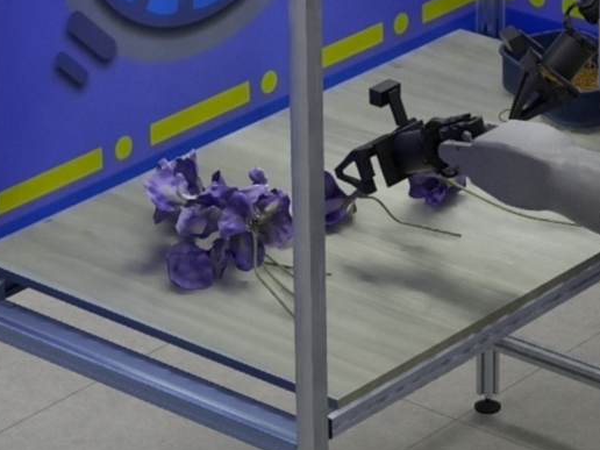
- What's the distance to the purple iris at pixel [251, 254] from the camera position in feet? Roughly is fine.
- 14 ft.
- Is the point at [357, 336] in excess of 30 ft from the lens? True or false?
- False.
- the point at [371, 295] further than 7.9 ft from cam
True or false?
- True.
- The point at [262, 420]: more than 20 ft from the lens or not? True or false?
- False.
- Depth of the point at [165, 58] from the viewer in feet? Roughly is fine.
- 15 ft.
